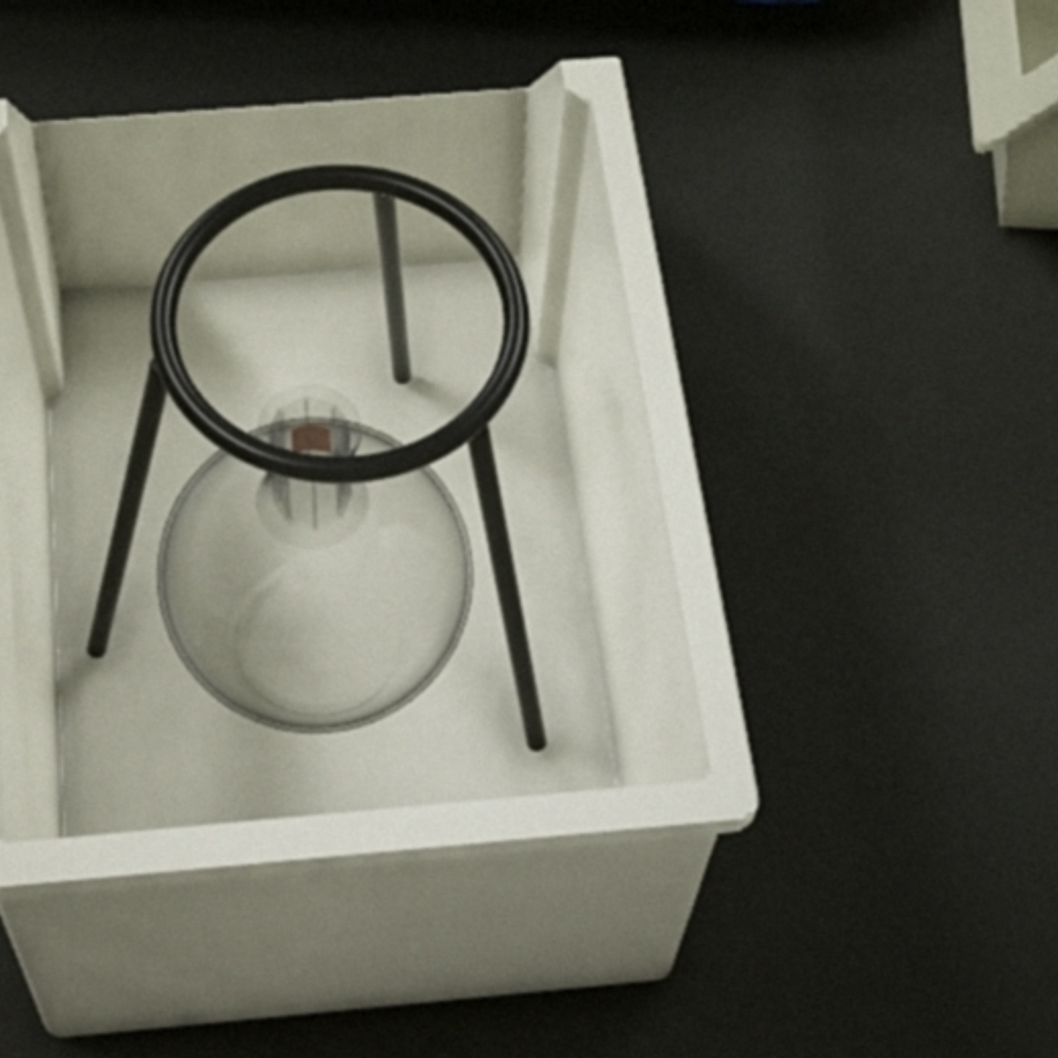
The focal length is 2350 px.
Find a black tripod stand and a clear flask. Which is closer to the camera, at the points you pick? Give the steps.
Black tripod stand: pixel (333, 468), depth: about 48.4 cm
Clear flask: pixel (244, 613), depth: about 53.8 cm
Compare the depths: 48.4 < 53.8
Closer: black tripod stand
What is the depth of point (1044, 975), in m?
0.569
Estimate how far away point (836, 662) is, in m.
0.608
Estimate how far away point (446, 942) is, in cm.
52.5
